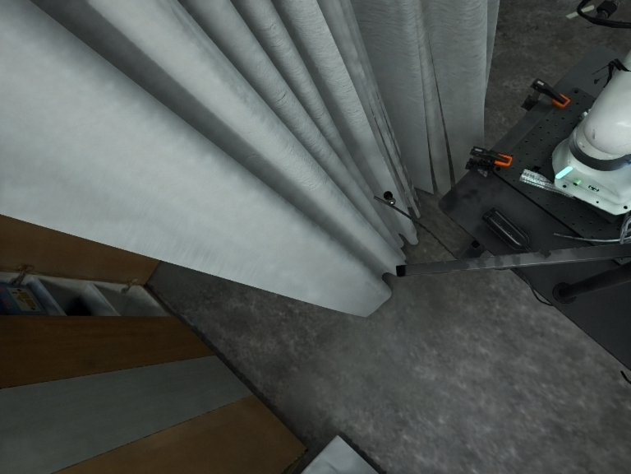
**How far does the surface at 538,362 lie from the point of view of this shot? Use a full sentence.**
The depth of the surface at 538,362 is 64.5 inches.

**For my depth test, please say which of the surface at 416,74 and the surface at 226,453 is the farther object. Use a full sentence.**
Of the surface at 416,74 and the surface at 226,453, the camera is farther from the surface at 226,453.

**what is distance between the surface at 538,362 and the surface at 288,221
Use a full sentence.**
A straight line from the surface at 538,362 to the surface at 288,221 would be 58.1 inches long.

